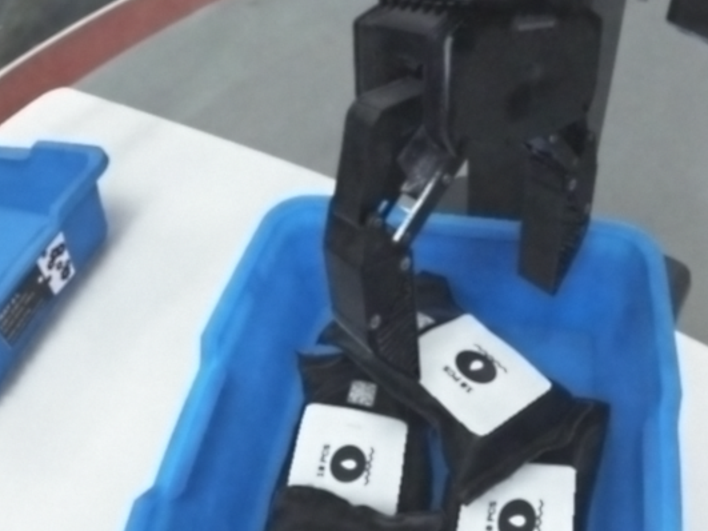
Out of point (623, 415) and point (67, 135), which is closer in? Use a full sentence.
Depth-wise, of point (623, 415) and point (67, 135), the nearer is point (623, 415).
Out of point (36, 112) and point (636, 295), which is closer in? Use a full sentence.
Depth-wise, of point (36, 112) and point (636, 295), the nearer is point (636, 295).
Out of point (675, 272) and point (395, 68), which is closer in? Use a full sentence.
Depth-wise, of point (675, 272) and point (395, 68), the nearer is point (395, 68).
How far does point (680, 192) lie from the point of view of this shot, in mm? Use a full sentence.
Point (680, 192) sits 1557 mm from the camera.
